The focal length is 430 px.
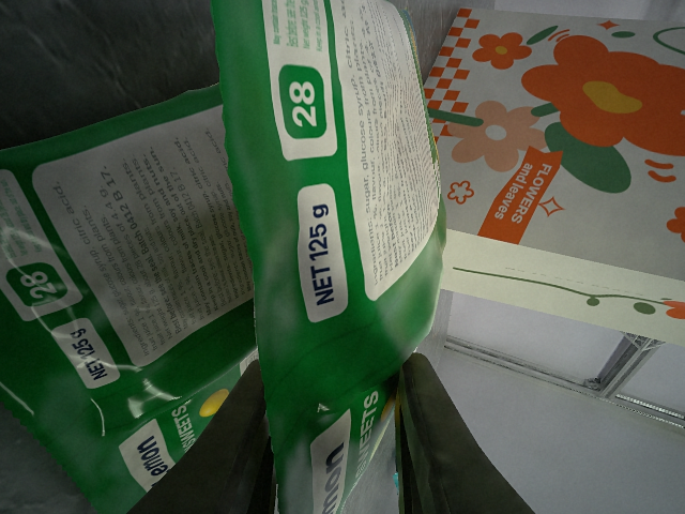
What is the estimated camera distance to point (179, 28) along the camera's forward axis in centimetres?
11.7

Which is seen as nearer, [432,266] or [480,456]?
[480,456]

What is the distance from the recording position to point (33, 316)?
0.09 metres

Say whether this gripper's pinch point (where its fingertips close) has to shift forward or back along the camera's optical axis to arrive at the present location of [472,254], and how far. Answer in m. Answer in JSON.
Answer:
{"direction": "forward", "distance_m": 0.191}

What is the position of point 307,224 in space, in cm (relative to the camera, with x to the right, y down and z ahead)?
(-0.5, -0.5, 6.2)

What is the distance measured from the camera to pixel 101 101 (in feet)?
0.34

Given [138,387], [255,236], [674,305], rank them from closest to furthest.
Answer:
[255,236], [138,387], [674,305]

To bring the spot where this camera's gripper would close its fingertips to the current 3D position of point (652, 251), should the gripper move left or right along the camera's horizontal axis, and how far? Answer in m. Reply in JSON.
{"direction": "right", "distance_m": 0.167}

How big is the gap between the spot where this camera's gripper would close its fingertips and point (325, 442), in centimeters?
2.1

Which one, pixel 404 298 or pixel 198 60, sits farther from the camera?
pixel 198 60

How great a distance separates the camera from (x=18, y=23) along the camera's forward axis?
8.4cm

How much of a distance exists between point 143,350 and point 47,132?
0.05 meters

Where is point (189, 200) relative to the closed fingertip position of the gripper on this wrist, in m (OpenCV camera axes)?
(-0.034, -0.042, 0.001)

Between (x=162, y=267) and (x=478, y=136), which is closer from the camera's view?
(x=162, y=267)

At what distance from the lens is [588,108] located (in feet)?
0.92

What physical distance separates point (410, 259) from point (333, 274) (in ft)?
0.09

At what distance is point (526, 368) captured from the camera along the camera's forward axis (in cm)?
108.7

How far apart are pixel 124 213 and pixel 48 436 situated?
5.3cm

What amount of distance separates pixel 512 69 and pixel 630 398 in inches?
39.48

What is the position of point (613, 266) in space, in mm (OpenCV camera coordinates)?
(147, 5, 233)

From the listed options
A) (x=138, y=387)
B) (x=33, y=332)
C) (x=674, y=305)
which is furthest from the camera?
(x=674, y=305)

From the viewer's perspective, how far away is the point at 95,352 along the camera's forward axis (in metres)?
0.10

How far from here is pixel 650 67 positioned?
284 millimetres

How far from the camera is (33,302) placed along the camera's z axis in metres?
0.08

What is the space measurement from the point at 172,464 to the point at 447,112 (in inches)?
10.79

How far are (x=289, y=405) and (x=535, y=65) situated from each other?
0.33 metres

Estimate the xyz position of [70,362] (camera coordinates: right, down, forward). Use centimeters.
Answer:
(-6.0, 2.3, 9.5)
